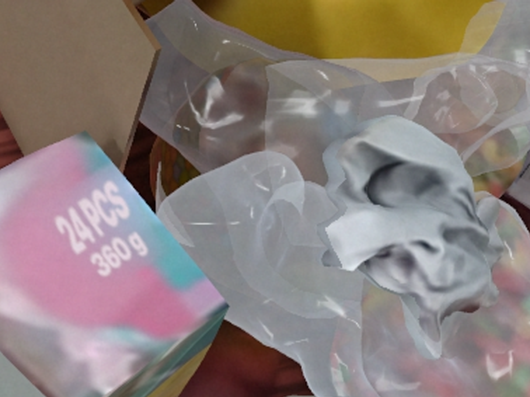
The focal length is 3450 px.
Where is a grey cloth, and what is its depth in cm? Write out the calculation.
Position in the image: (429, 208)
Edge pixels: (322, 161), (491, 277)
Apparent span = √((491 - 322)² + (277 - 161)²) = 205 px
Real span ≈ 12.5 cm
Depth = focal length · real span / apparent span = 3450 · 12.5 / 205 = 210.4 cm
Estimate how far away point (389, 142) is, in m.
2.028
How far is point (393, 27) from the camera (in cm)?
209.1
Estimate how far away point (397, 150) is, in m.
2.027
